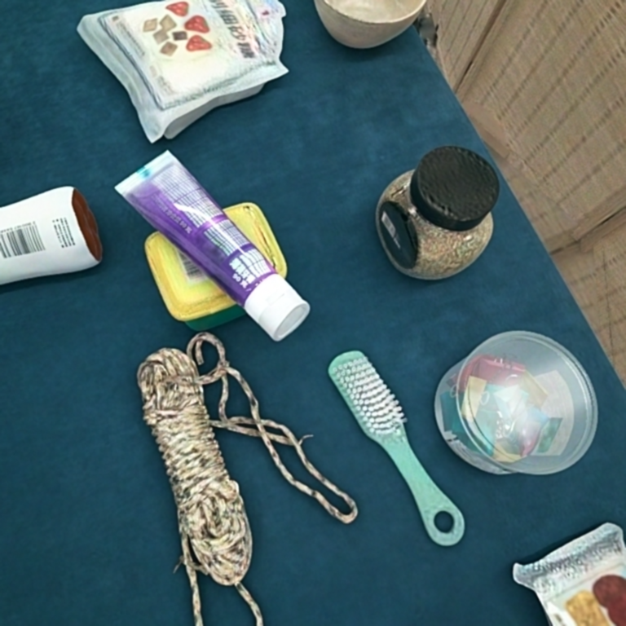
(1) The beige braided rope seen at x=178, y=391 from the white bottle seen at x=43, y=230, distance? (Unit: millimetres)
Solution: 155 mm.
(2) What depth does the camera see the white bottle at? (Unit: millimetres)
Solution: 363 mm.
(3) How far is the white snack bag seen at x=174, y=67 away from the purple toothpaste tube seen at x=226, y=243? (Unit: millimetres)
Solution: 215 mm.
(4) Looking at the picture, what's the actual width of the purple toothpaste tube? (Unit: millimetres)
Solution: 40 mm.
(5) Who's farther from the camera here, the green brush or the purple toothpaste tube?
Solution: The green brush.
